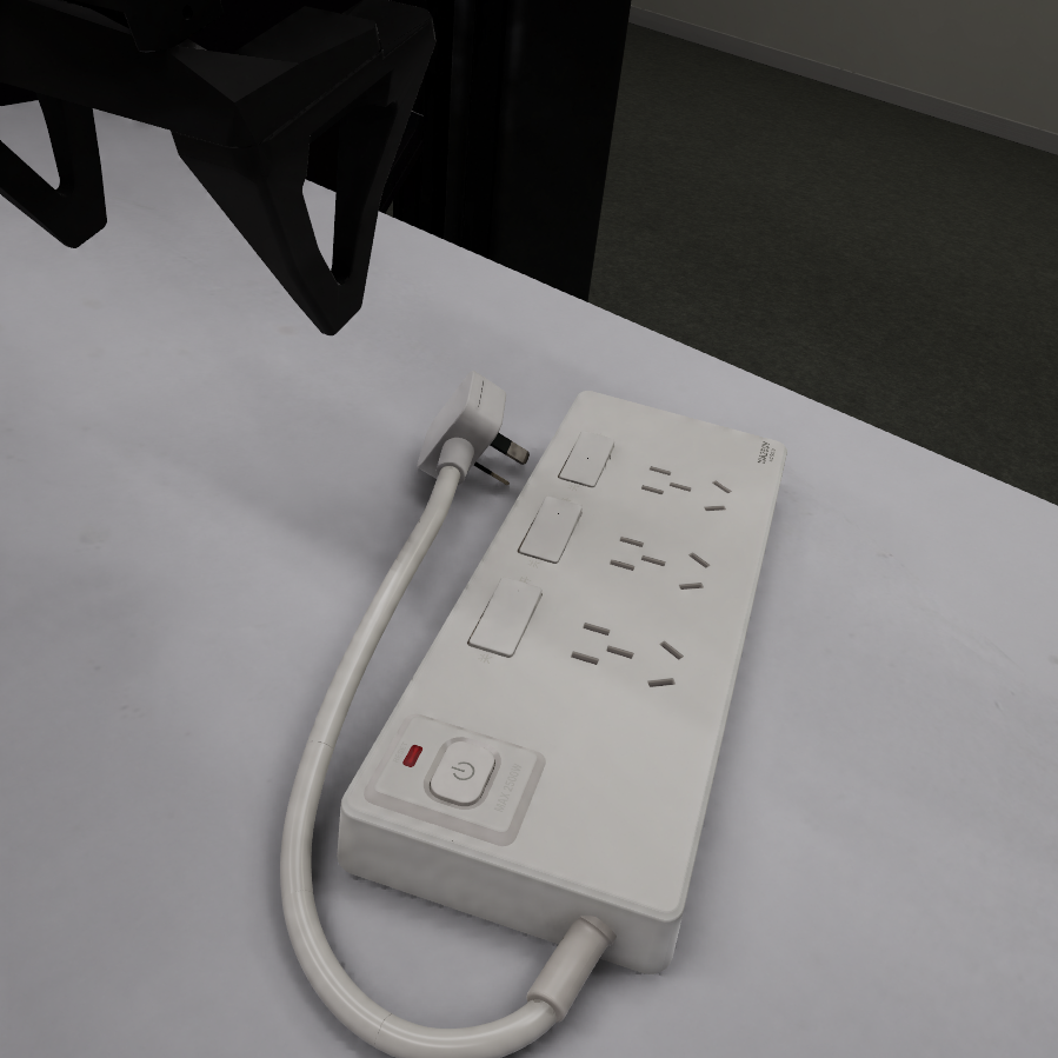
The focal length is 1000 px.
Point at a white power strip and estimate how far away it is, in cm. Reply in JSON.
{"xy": [593, 790], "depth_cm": 25.8}
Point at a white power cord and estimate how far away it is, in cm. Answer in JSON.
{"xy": [510, 1033], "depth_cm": 22.3}
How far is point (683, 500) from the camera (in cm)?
36.0
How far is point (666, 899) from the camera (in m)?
0.24
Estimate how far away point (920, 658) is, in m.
0.35
